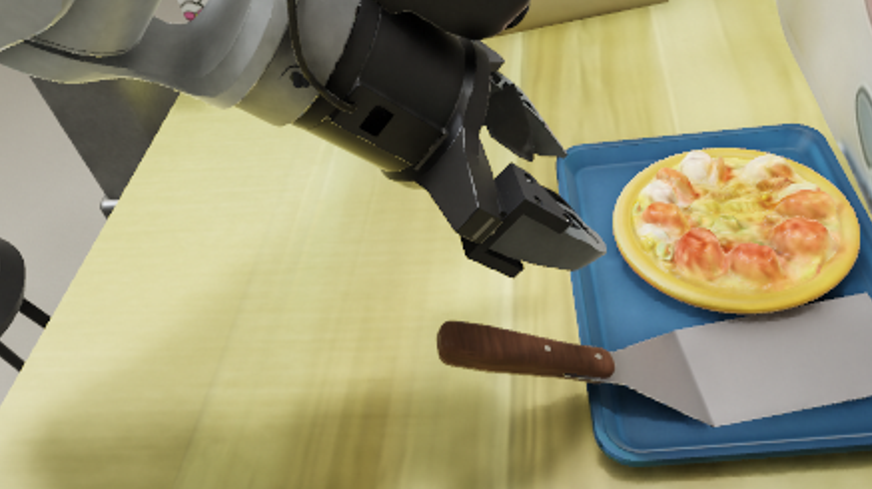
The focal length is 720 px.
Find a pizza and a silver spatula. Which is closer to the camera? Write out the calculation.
Pizza: pixel (775, 212), depth ~ 51.7 cm
Silver spatula: pixel (671, 372), depth ~ 45.0 cm
Depths: 45.0 < 51.7
Closer to the camera: silver spatula
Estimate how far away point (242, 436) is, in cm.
46.4
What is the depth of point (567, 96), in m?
0.673
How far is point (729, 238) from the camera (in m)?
0.506
